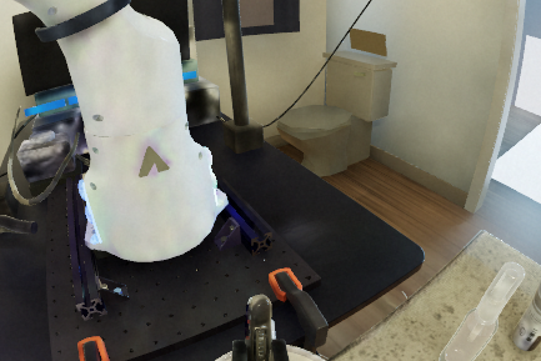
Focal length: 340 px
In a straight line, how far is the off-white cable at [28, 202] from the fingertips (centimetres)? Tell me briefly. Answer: About 36.8 cm straight-line.
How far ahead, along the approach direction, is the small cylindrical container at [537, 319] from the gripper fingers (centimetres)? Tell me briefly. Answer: 5.3 cm.
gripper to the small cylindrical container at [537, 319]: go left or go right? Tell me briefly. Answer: Looks like right.
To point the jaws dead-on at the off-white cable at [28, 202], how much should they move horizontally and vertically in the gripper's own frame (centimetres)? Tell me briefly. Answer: It's 29.6 cm left and 4.6 cm up.
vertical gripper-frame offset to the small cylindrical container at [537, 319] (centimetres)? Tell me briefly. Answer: You need 4.4 cm down.
